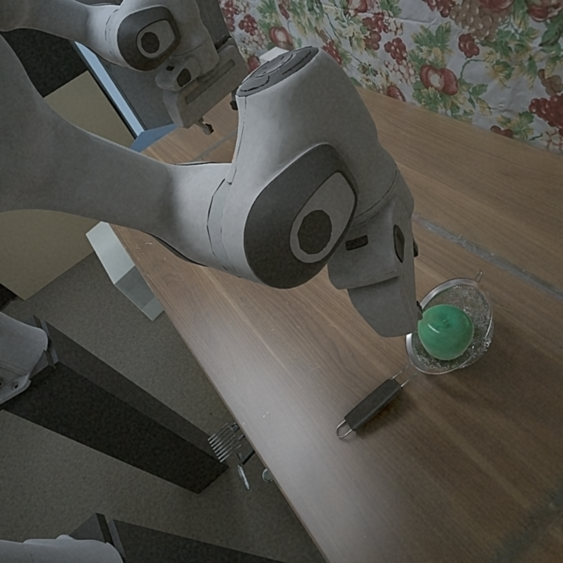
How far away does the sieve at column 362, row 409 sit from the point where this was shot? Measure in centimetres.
Looks like 57.4cm.

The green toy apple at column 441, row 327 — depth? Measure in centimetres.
Roughly 54.3cm from the viewpoint.

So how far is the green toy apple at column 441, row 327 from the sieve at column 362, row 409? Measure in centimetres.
Just about 15.5cm.

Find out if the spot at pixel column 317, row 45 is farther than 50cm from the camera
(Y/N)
Y

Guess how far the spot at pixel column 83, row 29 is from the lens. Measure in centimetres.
Close to 73.2cm.

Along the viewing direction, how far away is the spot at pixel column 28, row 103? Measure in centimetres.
Approximately 20.4cm.

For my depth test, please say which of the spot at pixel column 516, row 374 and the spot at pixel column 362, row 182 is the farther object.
Farther: the spot at pixel column 516, row 374

